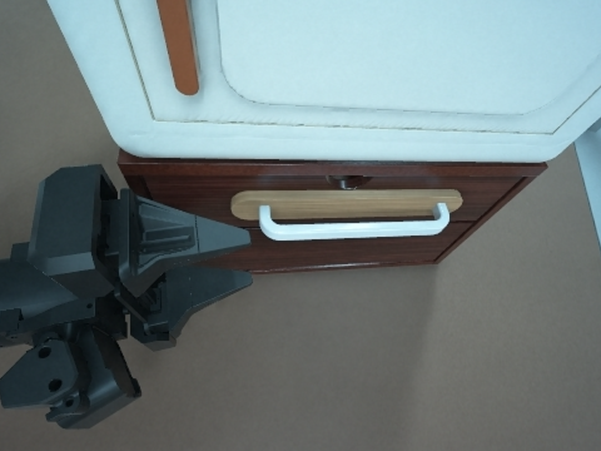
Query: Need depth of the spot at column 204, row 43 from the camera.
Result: ~6.3 inches
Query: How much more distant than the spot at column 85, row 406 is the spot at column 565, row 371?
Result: ~8.7 inches
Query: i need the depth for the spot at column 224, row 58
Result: ~6.4 inches
